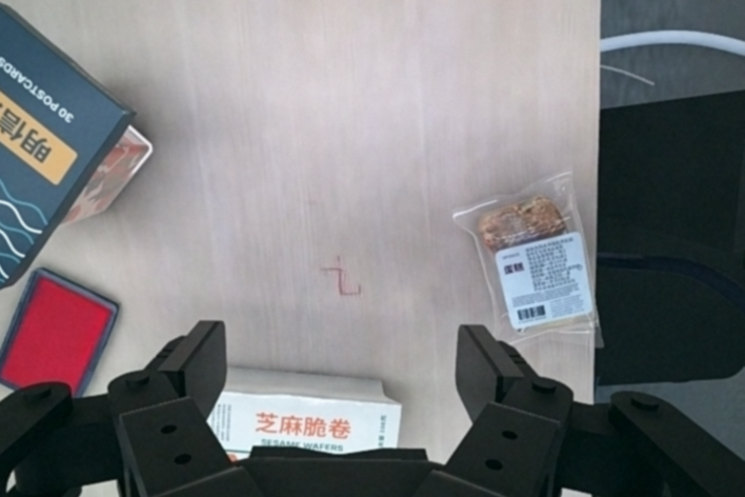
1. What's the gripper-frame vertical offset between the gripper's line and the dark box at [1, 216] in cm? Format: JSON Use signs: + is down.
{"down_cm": -2.2}
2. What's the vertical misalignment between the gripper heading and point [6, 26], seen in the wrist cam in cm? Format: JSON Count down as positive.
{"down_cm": -12.9}
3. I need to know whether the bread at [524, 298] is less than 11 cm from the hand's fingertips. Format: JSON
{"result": false}
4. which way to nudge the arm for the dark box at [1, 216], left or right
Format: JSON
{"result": "left"}
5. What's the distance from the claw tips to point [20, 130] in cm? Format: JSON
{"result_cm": 25.1}
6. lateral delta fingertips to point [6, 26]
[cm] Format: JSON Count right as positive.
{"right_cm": -19.0}
